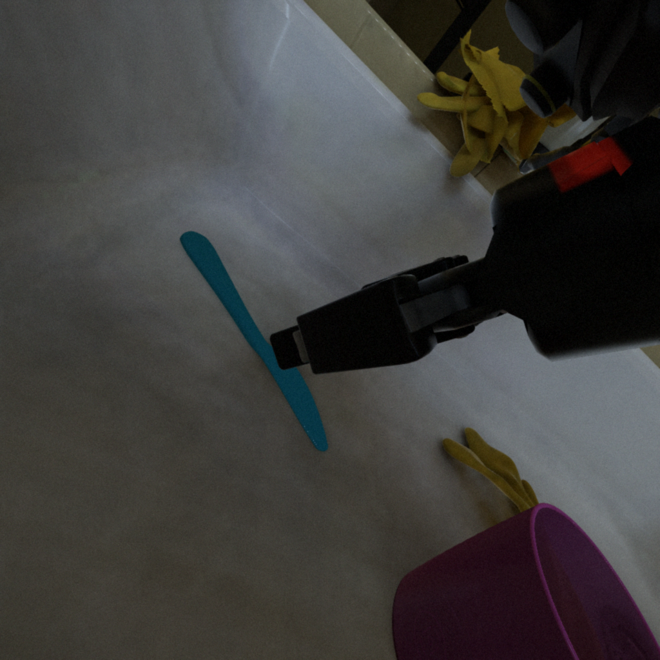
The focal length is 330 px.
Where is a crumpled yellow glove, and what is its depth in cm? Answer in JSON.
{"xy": [492, 124], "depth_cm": 26.1}
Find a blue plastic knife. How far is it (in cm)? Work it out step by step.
Pixel: (196, 250)
Opposite edges: (189, 231), (326, 439)
Size in the image = √((326 − 189)² + (439 − 231)²) = 249 px
Real size ≈ 16.8 cm
Depth = focal length × real size / size in the image = 330 × 16.8 / 249 = 22.3 cm
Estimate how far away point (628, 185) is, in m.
0.091
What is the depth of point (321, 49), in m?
0.260
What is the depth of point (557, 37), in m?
0.094
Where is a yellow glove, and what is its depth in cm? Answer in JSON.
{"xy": [502, 474], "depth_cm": 26.8}
